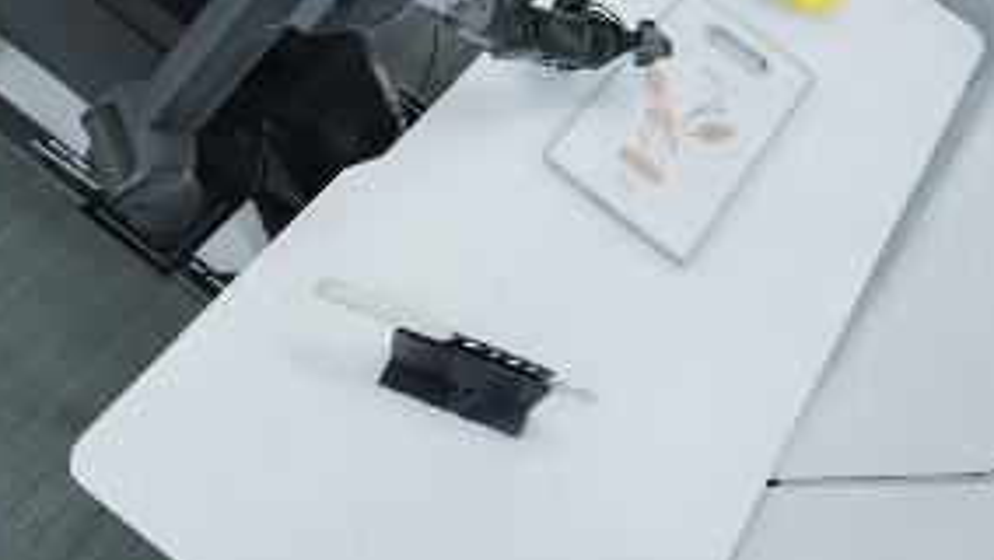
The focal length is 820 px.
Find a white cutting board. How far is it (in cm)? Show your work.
Pixel: (691, 113)
Edge pixels: (616, 69), (751, 174)
Apparent span = √((751 - 616)² + (174 - 69)²) = 171 px
Actual span ≈ 22.2 cm
Distance = focal length · actual span / apparent span = 820 · 22.2 / 171 = 106.5 cm
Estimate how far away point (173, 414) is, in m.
0.798
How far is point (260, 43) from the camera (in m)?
0.653
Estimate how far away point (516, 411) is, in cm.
86.7
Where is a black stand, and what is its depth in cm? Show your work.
Pixel: (495, 407)
Edge pixels: (392, 356), (528, 410)
Apparent span = √((528 - 392)² + (410 - 356)²) = 146 px
Actual span ≈ 15.3 cm
Distance = focal length · actual span / apparent span = 820 · 15.3 / 146 = 85.9 cm
